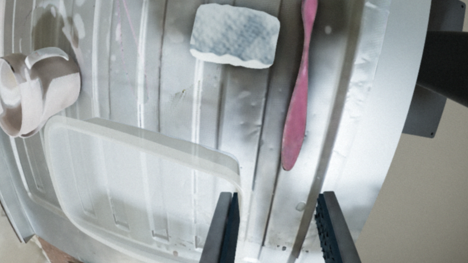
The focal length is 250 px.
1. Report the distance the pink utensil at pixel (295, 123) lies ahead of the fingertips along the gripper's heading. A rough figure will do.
10 centimeters.
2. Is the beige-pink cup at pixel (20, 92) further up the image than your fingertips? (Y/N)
Y.
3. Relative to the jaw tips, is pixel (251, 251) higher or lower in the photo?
Lower.
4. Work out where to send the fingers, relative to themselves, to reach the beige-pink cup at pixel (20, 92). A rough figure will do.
Left: 22 centimeters, then up: 6 centimeters, then forward: 3 centimeters.
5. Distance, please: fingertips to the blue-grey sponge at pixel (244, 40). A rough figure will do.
14 centimeters.
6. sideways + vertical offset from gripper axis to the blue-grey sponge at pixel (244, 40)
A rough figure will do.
Left: 3 centimeters, then up: 8 centimeters.
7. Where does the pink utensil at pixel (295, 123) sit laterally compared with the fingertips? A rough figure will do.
Right: 2 centimeters.
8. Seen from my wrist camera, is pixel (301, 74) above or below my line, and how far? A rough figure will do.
Up: 5 centimeters.
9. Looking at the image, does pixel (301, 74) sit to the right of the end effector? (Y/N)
Y.
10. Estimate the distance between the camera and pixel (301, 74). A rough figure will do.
21 centimeters.
